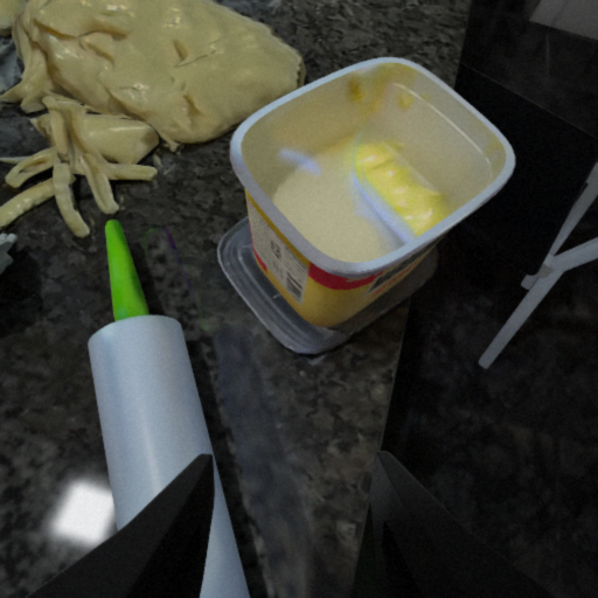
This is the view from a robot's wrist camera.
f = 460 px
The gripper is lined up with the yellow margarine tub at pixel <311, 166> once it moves 0.8 cm right and 4.6 cm up.
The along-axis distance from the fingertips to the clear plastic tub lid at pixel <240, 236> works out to 21.6 cm.
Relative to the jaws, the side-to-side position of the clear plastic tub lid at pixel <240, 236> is 3.9 cm left.
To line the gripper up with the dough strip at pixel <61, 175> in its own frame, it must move 3.8 cm up.
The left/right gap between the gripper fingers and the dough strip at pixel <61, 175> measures 15.5 cm left.
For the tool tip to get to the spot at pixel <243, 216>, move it 3.8 cm left, 0.9 cm up and 23.1 cm forward.
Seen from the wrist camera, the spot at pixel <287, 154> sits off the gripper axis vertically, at 5.4 cm up.
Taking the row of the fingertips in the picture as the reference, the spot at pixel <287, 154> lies above it.
